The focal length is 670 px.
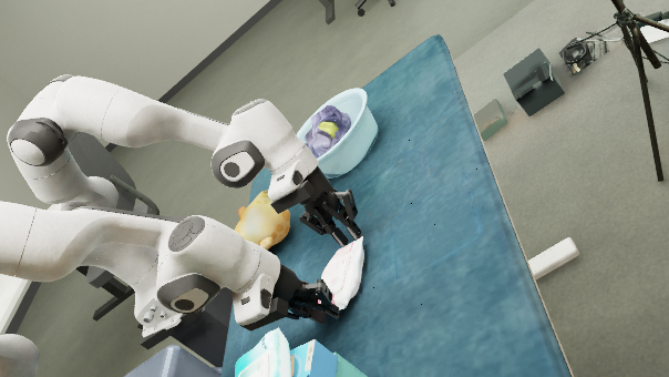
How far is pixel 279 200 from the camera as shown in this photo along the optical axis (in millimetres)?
1301

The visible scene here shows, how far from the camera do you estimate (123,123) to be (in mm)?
1282

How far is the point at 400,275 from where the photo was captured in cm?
123.2

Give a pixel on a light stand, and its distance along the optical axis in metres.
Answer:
[621, 18], 1.873 metres

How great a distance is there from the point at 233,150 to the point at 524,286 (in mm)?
596

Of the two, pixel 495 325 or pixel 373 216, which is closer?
pixel 495 325

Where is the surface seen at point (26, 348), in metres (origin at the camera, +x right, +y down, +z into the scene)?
(-0.579, 0.300, 1.267)

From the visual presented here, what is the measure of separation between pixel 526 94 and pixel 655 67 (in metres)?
0.65

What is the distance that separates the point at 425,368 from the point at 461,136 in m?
0.54

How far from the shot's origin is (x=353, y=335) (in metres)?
1.21

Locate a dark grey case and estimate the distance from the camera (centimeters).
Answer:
(523,78), 266.5 centimeters

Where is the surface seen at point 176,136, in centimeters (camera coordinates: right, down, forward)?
(-32.8, -10.7, 140.1)

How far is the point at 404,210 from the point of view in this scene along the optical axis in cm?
136.2

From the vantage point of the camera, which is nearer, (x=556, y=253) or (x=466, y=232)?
(x=466, y=232)

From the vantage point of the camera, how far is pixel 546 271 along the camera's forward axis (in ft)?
6.71

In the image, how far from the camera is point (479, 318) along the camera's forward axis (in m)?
1.03

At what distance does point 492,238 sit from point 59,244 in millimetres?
688

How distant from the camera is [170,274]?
3.592 feet
